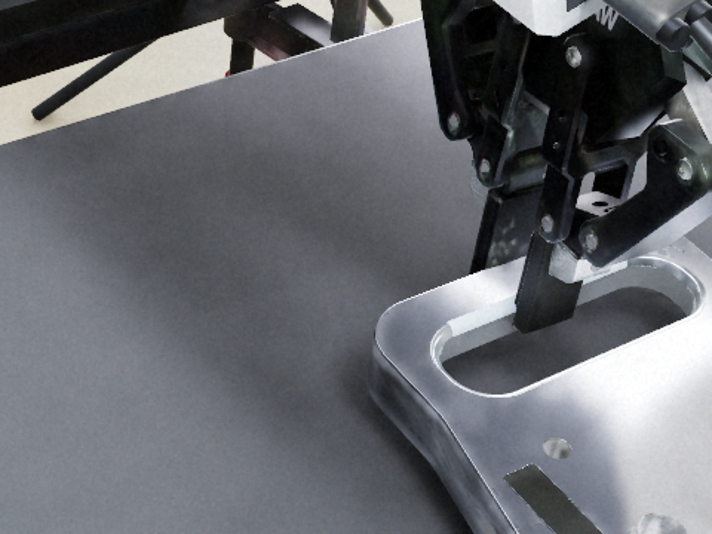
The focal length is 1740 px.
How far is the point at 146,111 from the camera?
654 millimetres

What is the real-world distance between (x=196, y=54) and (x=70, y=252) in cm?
150.7

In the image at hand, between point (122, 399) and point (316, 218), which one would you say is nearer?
point (122, 399)

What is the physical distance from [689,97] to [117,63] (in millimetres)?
1461

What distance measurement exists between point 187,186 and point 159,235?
31 millimetres

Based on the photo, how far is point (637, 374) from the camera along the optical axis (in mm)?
526

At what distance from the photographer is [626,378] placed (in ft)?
1.72

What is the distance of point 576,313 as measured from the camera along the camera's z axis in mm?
589

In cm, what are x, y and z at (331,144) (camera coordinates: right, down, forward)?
(-0.9, -4.6, 65.1)

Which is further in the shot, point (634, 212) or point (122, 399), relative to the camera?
point (122, 399)

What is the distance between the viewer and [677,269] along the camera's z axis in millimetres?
568

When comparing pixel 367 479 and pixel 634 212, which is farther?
pixel 367 479

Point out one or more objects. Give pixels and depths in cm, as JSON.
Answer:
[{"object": "black pole", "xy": [82, 85], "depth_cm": 189.1}]

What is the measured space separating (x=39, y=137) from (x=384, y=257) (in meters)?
0.14

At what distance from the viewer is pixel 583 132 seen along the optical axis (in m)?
0.49

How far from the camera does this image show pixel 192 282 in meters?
0.58

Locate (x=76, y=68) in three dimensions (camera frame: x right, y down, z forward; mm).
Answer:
(-324, -229, 2012)

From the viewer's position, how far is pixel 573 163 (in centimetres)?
49.9
